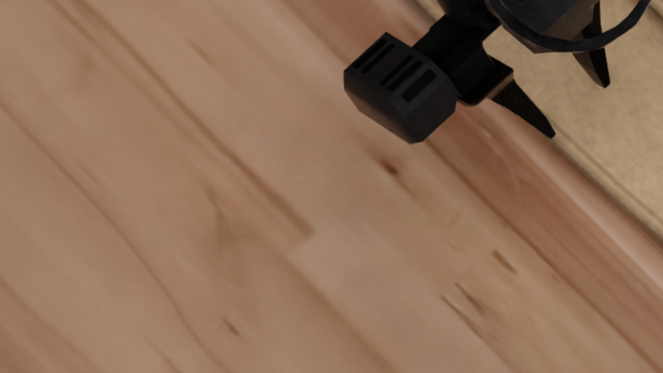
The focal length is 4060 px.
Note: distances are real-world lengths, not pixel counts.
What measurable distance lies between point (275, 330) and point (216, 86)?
0.461ft

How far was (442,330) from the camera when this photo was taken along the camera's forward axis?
2.102 meters

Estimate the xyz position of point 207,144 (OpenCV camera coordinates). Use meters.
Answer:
(-0.065, -0.022, 2.142)

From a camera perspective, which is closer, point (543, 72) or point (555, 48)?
point (555, 48)

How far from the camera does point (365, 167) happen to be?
213.6 cm

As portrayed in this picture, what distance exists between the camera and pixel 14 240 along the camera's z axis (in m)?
2.126

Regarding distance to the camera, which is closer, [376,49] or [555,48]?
[555,48]

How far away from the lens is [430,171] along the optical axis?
2134 mm

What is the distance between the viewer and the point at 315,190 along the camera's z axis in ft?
6.994

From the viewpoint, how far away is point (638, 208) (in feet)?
6.949

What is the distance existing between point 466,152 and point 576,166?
2.31 inches

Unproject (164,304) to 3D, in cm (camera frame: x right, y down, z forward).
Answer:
(-8.7, 6.1, 211.1)

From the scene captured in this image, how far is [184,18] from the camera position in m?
2.169

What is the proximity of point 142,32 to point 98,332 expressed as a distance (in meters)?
0.170

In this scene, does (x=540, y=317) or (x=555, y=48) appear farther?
(x=540, y=317)

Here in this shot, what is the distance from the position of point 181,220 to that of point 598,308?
8.77 inches

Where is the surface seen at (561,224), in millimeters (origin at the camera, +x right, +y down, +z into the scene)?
(120, 20, 2121)

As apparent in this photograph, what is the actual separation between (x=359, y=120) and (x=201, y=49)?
3.70 inches

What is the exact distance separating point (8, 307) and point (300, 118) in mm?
184

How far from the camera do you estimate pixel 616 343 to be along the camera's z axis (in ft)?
6.881

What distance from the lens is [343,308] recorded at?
2.108 meters
